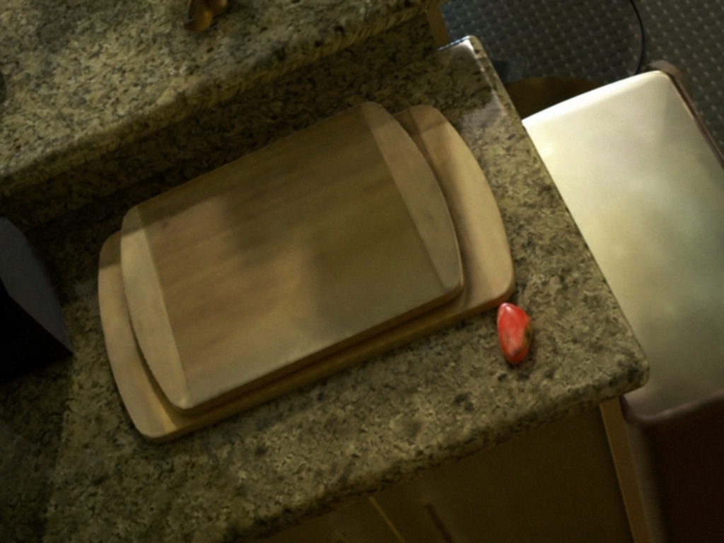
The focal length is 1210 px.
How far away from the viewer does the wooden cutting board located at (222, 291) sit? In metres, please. ~1.30 m
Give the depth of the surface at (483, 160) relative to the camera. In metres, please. ~1.34 m
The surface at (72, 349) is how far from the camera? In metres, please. ~1.36 m
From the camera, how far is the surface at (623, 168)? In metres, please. ~1.52 m
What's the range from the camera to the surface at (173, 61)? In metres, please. ~1.39 m
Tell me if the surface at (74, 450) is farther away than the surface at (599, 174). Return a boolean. false
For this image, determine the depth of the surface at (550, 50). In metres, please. ~2.52 m
